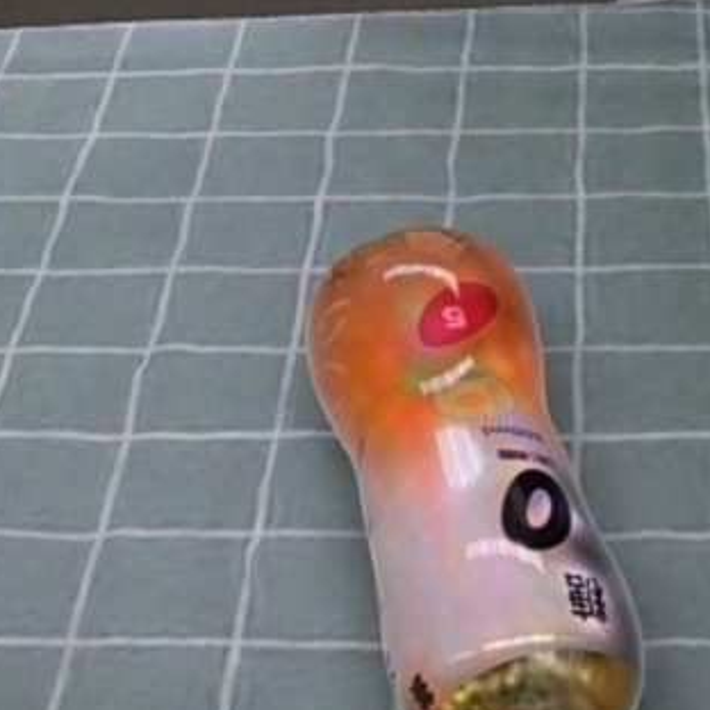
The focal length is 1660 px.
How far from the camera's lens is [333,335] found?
0.49 metres

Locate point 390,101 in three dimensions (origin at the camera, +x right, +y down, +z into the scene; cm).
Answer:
(1.4, -10.0, 65.1)

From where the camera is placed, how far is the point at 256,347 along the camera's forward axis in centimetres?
56.2

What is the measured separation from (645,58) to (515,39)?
2.13 inches

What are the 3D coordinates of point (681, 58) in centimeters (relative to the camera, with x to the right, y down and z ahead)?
(13.0, -11.8, 65.0)

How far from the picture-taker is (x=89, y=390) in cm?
55.7

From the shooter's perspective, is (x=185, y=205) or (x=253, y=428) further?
(x=185, y=205)

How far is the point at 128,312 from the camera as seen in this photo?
581 mm

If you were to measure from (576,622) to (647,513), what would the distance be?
102 millimetres

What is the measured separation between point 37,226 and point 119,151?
0.161 feet

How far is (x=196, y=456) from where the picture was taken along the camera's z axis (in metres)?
0.53

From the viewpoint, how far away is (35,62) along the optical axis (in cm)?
69.4

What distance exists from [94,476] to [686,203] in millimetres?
229

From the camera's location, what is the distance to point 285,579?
0.49 metres

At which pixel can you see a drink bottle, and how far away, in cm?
(428, 358), 46.4 cm

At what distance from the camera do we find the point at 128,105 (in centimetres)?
66.7
